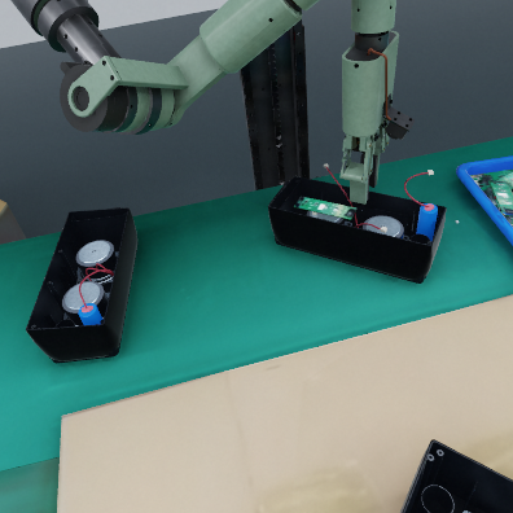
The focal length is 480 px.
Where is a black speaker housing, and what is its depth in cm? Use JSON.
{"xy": [394, 245], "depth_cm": 59.1}
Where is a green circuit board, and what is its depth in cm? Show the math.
Location: (345, 214)
Endpoints: (296, 203), (353, 215)
Size in the image = sqrt((353 - 296)^2 + (215 - 203)^2) = 58 px
Real size: about 8.2 cm
Distance = focal length * real size / size in the image = 480 * 8.2 / 58 = 67.9 cm
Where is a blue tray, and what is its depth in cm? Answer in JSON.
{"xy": [479, 167], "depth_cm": 74.6}
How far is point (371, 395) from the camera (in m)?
0.49
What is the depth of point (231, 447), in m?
0.47
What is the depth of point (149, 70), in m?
0.50
